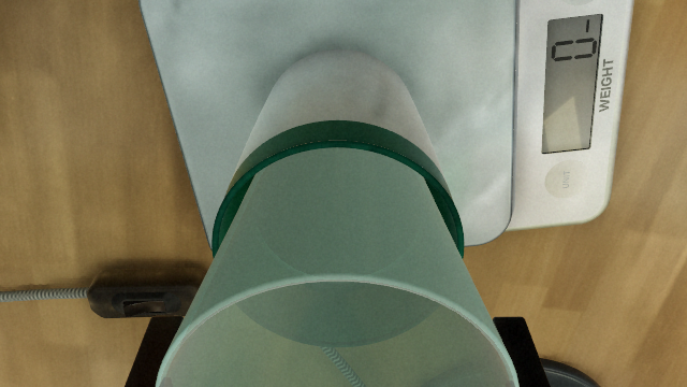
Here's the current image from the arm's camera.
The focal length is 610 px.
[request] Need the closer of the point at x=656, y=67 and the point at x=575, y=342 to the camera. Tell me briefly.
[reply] The point at x=656, y=67 is closest.
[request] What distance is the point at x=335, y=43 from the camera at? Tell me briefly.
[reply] Approximately 24.7 cm.
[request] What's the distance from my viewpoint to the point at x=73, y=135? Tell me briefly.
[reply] I'd estimate 29.9 cm.
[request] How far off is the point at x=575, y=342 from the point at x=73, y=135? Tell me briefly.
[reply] Roughly 30.8 cm in a straight line.
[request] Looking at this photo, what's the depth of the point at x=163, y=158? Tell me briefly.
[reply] It's 30.5 cm away.
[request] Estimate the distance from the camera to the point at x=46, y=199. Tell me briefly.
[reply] That's 31.8 cm.
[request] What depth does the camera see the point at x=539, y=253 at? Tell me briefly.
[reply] Somewhere near 33.5 cm.
